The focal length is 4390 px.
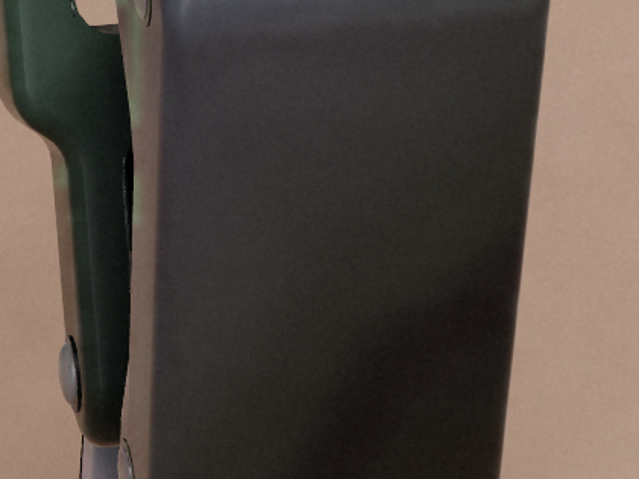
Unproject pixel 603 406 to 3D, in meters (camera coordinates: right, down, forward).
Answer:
(0.038, 0.023, 0.592)

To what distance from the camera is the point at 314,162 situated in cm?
30.4

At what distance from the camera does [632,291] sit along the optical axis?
608mm

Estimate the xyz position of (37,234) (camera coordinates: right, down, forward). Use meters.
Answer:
(-0.039, -0.001, 0.608)

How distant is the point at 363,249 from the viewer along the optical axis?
310 millimetres

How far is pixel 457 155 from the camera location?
0.306 m

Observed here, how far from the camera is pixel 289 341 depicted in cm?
31.4

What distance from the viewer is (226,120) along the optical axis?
0.299 m

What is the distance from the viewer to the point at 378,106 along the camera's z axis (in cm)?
30.2

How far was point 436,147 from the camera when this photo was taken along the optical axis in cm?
30.5

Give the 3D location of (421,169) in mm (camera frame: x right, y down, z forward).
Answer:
(7, -5, 306)

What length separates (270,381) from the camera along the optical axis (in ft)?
1.038
